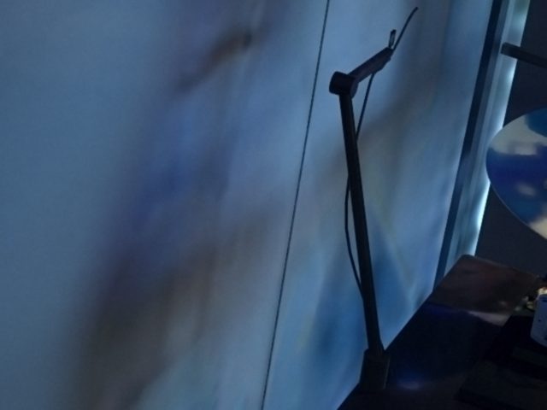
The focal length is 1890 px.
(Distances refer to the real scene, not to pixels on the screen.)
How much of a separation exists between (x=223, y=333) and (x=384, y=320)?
39.71 inches

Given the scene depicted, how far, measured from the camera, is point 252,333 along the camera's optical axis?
412.9cm

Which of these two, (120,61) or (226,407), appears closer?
(120,61)

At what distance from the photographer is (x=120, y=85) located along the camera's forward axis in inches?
126.11

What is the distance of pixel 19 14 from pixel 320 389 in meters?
2.021

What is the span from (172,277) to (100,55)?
0.678m

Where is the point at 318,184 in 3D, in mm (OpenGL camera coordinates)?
(99, 46, -4167)

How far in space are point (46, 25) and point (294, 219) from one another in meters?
1.292

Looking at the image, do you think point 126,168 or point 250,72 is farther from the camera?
point 250,72

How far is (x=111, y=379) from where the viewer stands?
3.576 m

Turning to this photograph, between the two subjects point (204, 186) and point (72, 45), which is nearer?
point (72, 45)

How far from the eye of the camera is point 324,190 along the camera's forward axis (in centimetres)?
421.1

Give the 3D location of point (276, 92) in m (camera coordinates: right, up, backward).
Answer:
(0.006, 0.226, -3.792)

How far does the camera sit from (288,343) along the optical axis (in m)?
4.348

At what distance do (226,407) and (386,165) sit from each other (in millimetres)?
753

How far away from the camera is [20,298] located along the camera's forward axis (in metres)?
3.152

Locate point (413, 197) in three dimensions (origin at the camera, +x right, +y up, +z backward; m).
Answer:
(0.353, 0.018, -4.775)

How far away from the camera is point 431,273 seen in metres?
5.132

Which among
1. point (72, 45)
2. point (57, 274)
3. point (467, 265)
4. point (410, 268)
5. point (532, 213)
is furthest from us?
point (410, 268)

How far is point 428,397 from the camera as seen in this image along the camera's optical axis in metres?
3.136

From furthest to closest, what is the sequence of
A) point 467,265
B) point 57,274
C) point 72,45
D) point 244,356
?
1. point 244,356
2. point 467,265
3. point 57,274
4. point 72,45

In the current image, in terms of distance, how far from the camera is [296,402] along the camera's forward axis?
4.533m

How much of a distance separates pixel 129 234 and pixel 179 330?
0.403 metres
